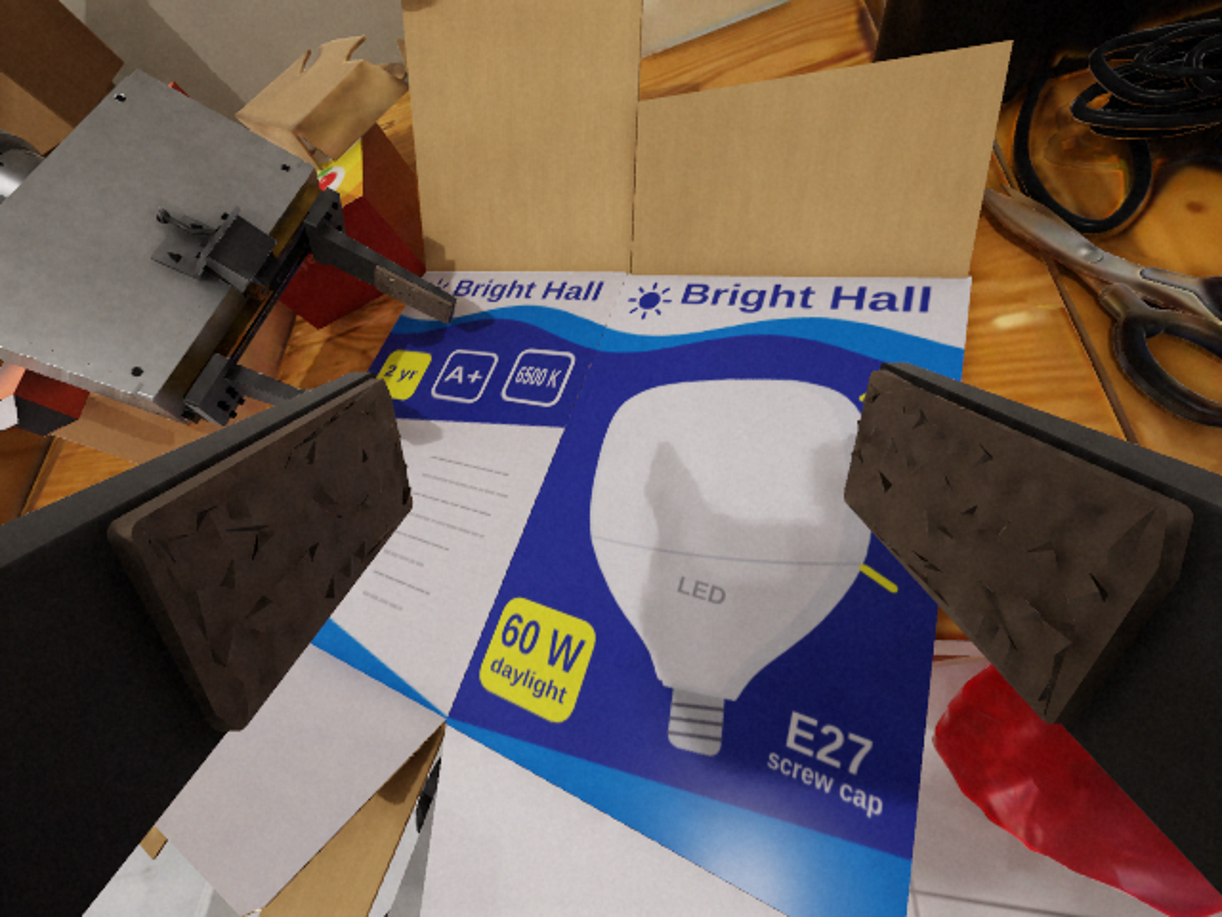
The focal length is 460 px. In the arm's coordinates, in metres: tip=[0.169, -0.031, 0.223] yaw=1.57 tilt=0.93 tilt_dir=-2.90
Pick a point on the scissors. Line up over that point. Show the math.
Scissors: pixel (1200, 304)
Where the gripper would land: (720, 584)
Offset right in the image ≈ 0.194 m
Offset up in the image ≈ 0.092 m
Image right, in the arm's axes = (cos(yaw), sin(yaw)) = (cos(1.57), sin(1.57)) = (0.001, 1.000)
Image up, in the arm's axes = (-sin(yaw), cos(yaw)) = (-1.000, 0.001)
Move = offset right * image right + offset up * image up = 0.194 * (0.001, 1.000) + 0.092 * (-1.000, 0.001) = (-0.092, 0.194) m
Goal = tip + move = (0.169, -0.031) + (-0.092, 0.194) = (0.077, 0.163) m
Length of the move = sqrt((-0.092)^2 + 0.194^2) = 0.215 m
Lined up already (within 0.02 m)? 0.215 >= 0.02, so no
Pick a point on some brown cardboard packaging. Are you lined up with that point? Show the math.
Brown cardboard packaging: pixel (359, 92)
Where the gripper would land: (720, 584)
Offset right in the image ≈ -0.216 m
Offset up in the image ≈ 0.362 m
Image right, in the arm's axes = (cos(yaw), sin(yaw)) = (cos(1.57), sin(1.57)) = (0.001, 1.000)
Image up, in the arm's axes = (-sin(yaw), cos(yaw)) = (-1.000, 0.001)
Move = offset right * image right + offset up * image up = -0.216 * (0.001, 1.000) + 0.362 * (-1.000, 0.001) = (-0.362, -0.216) m
Goal = tip + move = (0.169, -0.031) + (-0.362, -0.216) = (-0.193, -0.247) m
Length of the move = sqrt((-0.362)^2 + (-0.216)^2) = 0.422 m
Lined up (within 0.02 m)? 0.422 >= 0.02, so no
